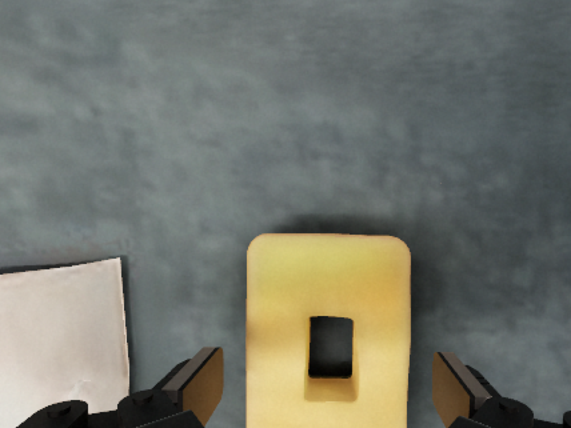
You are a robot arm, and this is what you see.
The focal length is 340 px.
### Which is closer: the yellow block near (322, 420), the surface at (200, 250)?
The yellow block near (322, 420)

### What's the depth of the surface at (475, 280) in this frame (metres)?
0.158 metres

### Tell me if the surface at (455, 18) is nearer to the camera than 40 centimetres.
Yes

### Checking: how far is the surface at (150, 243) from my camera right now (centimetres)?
18.3 centimetres

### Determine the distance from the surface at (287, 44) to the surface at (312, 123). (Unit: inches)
1.5 inches

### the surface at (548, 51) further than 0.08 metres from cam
Yes

